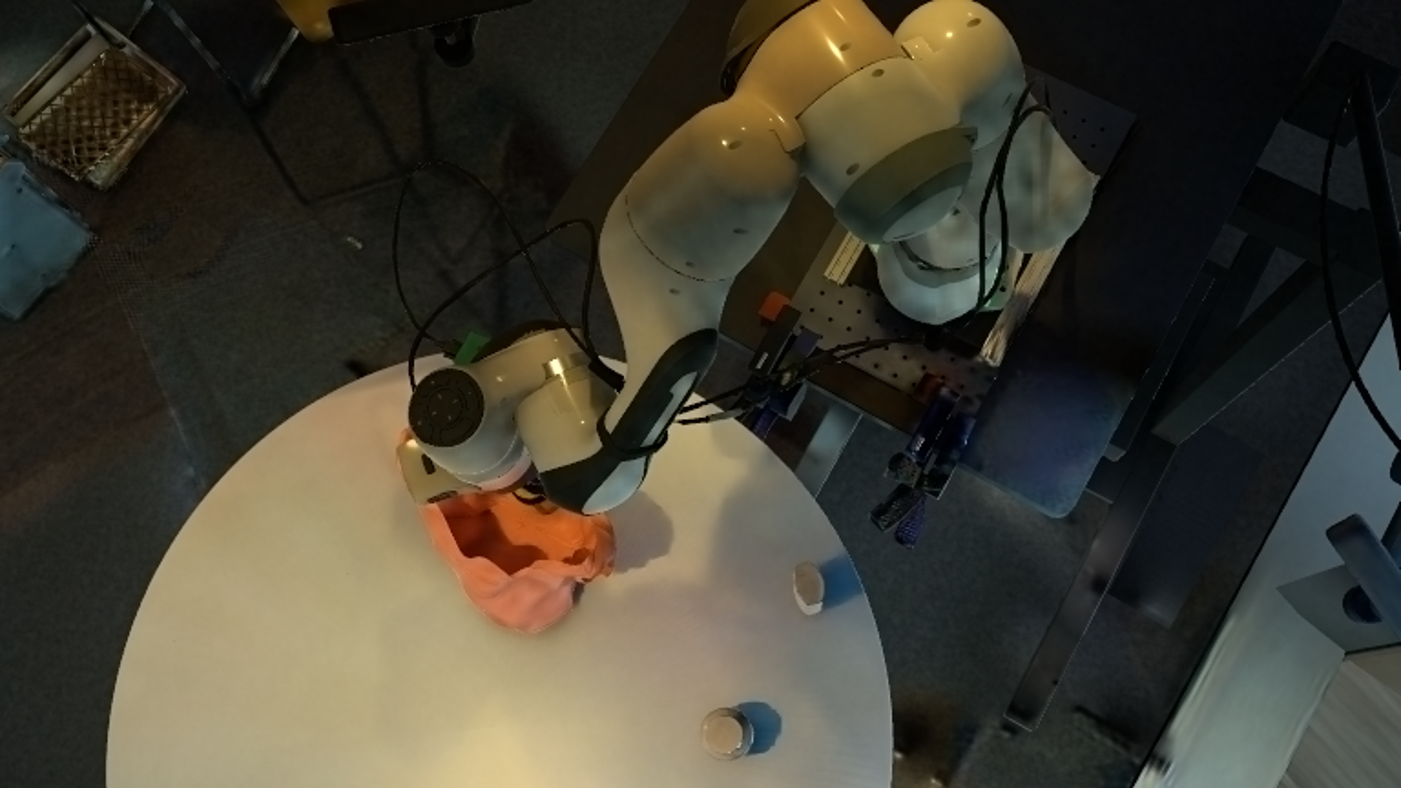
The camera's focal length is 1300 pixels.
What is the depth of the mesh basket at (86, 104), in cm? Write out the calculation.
Physical size: about 30.1 cm
Opposite edges: (45, 158), (142, 67)
Apparent size = sqrt((142 - 45)^2 + (158 - 67)^2) = 133 px
Depth = focal length * physical size / apparent size = 1300 * 30.1 / 133 = 294.2 cm
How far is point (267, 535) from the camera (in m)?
1.56
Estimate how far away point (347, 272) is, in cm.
280.3
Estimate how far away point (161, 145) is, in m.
2.92
